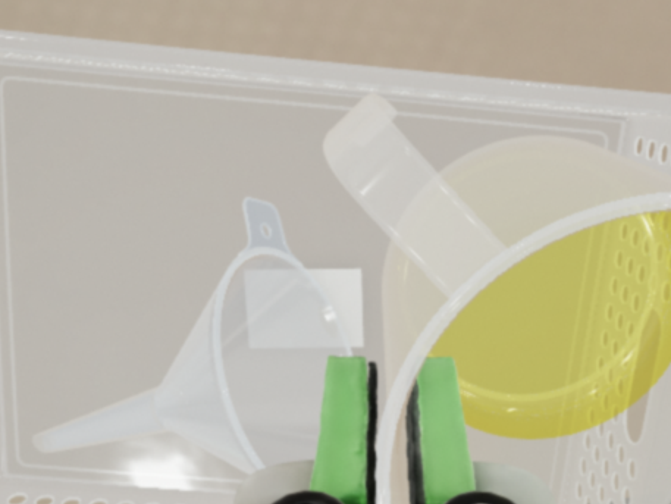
the clear plastic funnel at pixel (x=204, y=397) distance from lens: 27.5 cm.
the spot at (x=266, y=470) distance from lens: 11.7 cm.
further back: the spot at (x=347, y=391) or the spot at (x=524, y=58): The spot at (x=524, y=58).
the spot at (x=332, y=423) depth value: 12.3 cm.
